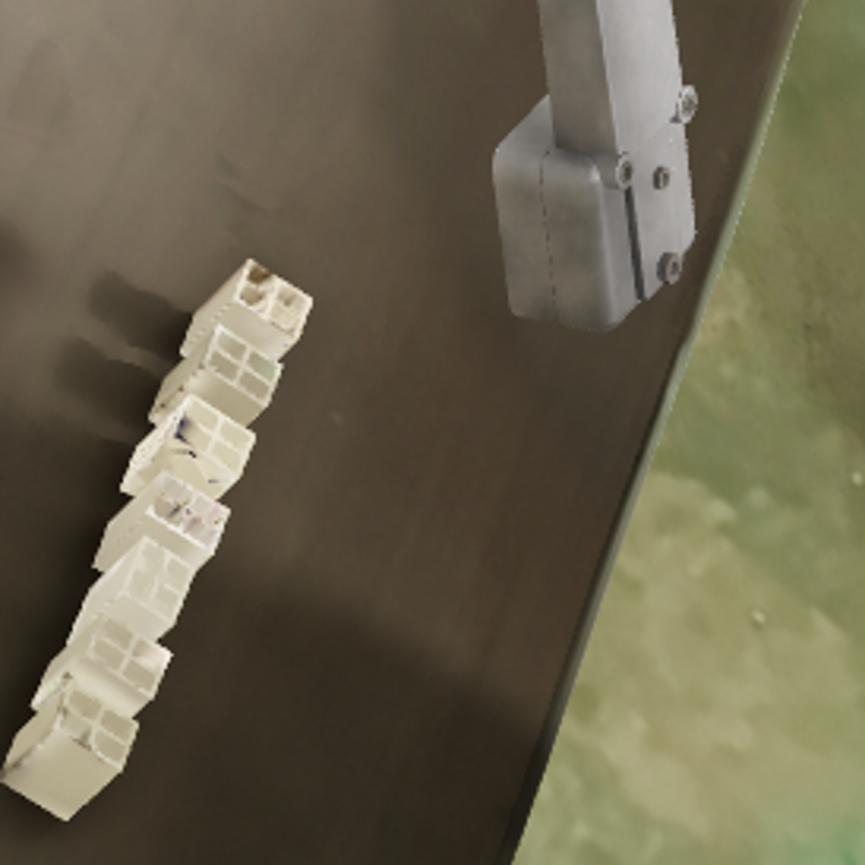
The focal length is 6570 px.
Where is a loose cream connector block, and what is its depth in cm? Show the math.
Location: (83, 765)
Edge pixels: (38, 802), (100, 700)
Size in the image = sqrt((100 - 38)^2 + (802 - 700)^2) = 119 px
True size: about 2.7 cm
Distance from the camera = focal length * true size / size in the image = 6570 * 2.7 / 119 = 149.1 cm
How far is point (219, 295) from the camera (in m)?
1.475
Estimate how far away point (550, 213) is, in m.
1.384
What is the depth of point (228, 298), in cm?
146.4
